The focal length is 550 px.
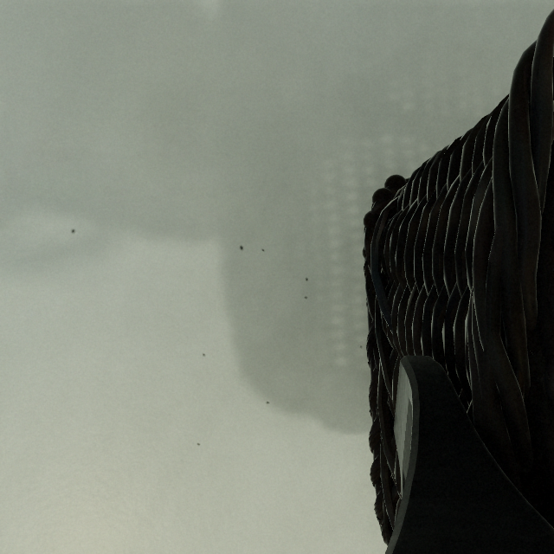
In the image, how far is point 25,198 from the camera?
20.2 cm

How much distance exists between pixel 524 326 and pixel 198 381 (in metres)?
0.16

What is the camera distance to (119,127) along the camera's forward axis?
8.42 inches

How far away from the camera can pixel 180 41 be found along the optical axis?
222 mm

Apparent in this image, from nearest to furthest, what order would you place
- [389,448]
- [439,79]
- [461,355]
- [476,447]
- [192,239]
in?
1. [476,447]
2. [461,355]
3. [389,448]
4. [192,239]
5. [439,79]

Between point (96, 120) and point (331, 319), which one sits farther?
point (331, 319)

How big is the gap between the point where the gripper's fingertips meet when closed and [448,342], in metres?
0.009

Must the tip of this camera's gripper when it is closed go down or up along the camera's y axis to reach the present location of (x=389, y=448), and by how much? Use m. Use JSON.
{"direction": "down", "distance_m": 0.028}

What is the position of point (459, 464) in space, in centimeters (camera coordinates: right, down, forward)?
(2.6, 2.7, 7.9)

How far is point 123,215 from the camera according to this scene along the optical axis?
0.706ft

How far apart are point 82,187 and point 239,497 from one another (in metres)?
0.14

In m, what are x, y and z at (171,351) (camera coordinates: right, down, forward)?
(-0.042, 0.030, 0.223)

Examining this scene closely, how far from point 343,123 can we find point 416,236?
4.80 inches

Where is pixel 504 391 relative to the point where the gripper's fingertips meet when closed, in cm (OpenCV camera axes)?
(-0.5, -0.5, -3.5)

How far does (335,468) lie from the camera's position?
0.25 metres

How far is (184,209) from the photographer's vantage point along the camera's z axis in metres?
0.22

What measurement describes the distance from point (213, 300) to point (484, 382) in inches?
5.98

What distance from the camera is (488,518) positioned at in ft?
0.22

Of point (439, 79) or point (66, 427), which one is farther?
point (439, 79)

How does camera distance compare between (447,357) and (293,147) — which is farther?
(293,147)

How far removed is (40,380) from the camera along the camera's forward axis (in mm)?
205

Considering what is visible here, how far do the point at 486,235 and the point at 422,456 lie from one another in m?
0.04

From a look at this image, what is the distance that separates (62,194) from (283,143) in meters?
0.09

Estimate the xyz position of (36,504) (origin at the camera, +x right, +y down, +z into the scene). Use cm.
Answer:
(-8.9, 8.4, 20.6)

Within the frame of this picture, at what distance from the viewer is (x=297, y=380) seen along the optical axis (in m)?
0.24

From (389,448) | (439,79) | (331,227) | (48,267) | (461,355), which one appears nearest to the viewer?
(461,355)

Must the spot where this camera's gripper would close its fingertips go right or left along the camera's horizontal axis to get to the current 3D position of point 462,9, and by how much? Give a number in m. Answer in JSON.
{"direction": "right", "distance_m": 0.051}
